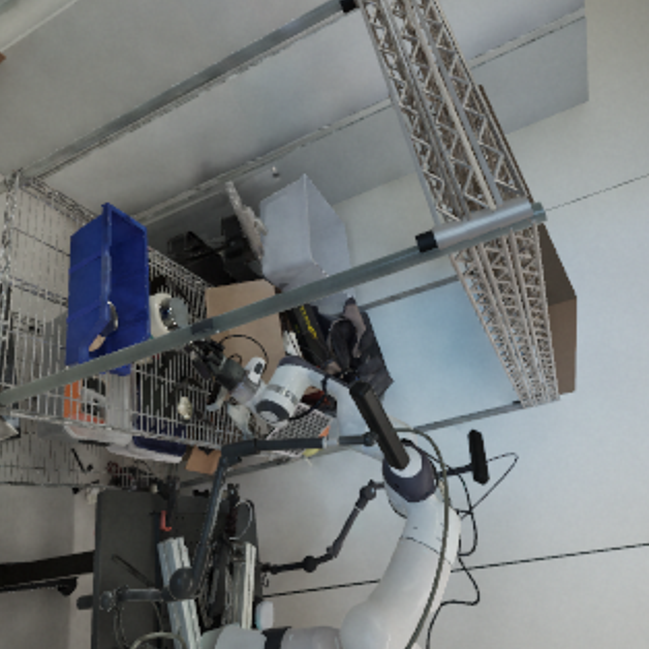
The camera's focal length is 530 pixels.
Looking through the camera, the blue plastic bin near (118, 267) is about 1.2 m away.
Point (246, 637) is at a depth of 1.1 m.
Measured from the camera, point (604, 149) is 2.1 m away.
